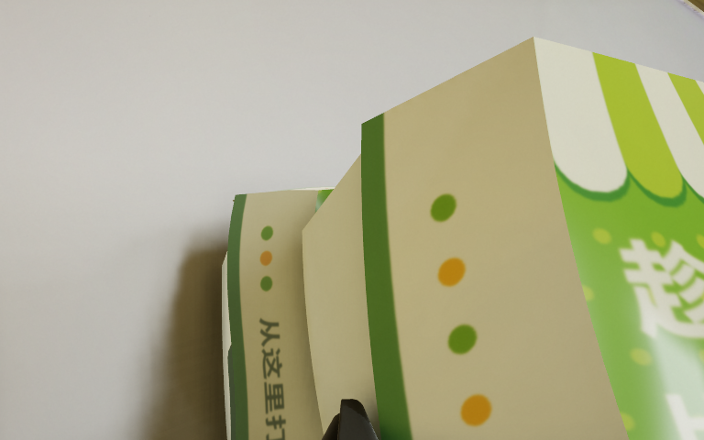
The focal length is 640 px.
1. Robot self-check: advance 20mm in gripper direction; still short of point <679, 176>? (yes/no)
No.
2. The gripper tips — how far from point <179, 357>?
About 101mm.
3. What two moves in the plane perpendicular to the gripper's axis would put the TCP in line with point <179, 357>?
Left 54mm, down 43mm.
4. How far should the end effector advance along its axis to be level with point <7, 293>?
About 66mm.
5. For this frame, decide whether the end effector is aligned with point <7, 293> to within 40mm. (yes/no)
No.
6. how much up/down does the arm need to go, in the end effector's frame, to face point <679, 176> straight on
Up 45mm.
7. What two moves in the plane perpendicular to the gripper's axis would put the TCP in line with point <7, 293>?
Left 96mm, down 16mm.
